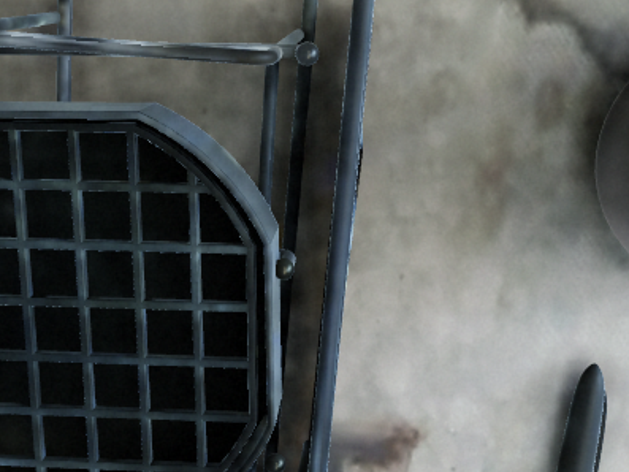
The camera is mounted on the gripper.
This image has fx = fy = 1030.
Prompt: Checking: how far is the point at (124,374) from my camera right now? No need to be exact.
Response: Roughly 11 in from the viewpoint.

Prompt: How much further from the lens than the point at (281,260) is the point at (594,3)? No need to be exact.
Response: That's about 3 in.

Prompt: How far from the camera would you say the point at (343,16) is? No need to be exact.
Response: Looks like 13 in.

Prompt: Say the depth of the point at (292,396). No need to be exact.
Response: Approximately 15 in.

